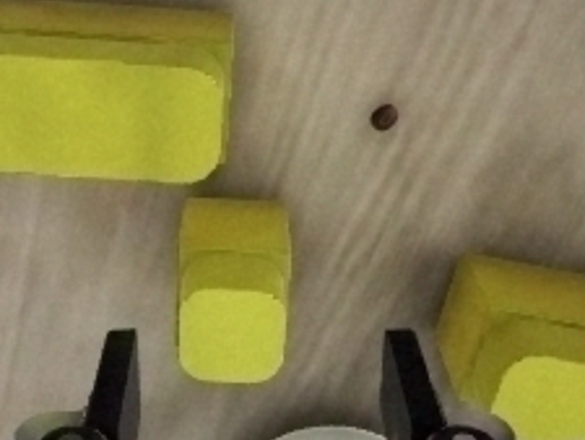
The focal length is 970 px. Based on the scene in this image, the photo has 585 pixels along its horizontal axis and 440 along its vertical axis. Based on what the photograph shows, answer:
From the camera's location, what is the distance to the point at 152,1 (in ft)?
0.901

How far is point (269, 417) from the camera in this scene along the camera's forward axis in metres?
0.328

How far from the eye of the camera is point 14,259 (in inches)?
11.88

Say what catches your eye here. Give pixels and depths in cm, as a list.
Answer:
- small yellow block (232,240): 26.8 cm

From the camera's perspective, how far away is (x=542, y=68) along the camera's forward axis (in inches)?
11.31

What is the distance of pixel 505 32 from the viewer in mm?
283

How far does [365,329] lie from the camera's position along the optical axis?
1.040 feet

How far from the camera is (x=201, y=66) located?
0.740 feet

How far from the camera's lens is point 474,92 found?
289mm

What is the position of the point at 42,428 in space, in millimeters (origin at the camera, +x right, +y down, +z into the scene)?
(-44, 37, 168)

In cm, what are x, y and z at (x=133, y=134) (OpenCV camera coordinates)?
(-3.7, -2.0, 22.7)
